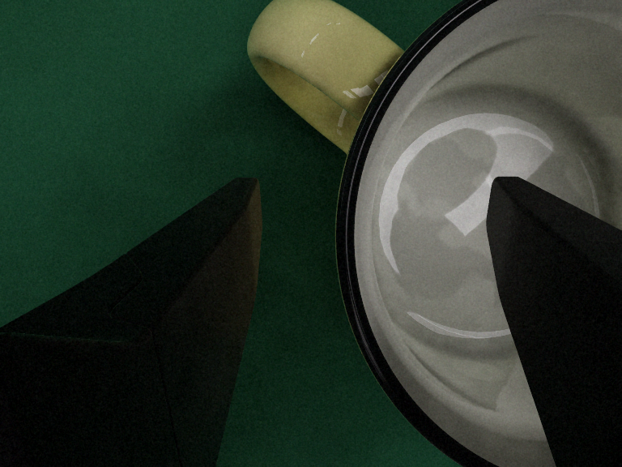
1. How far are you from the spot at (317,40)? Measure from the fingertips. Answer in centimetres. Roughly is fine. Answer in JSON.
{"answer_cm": 3}
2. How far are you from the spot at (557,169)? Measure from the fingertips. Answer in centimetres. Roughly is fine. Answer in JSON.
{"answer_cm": 10}
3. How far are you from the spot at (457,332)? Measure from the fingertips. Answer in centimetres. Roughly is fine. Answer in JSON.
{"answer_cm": 9}
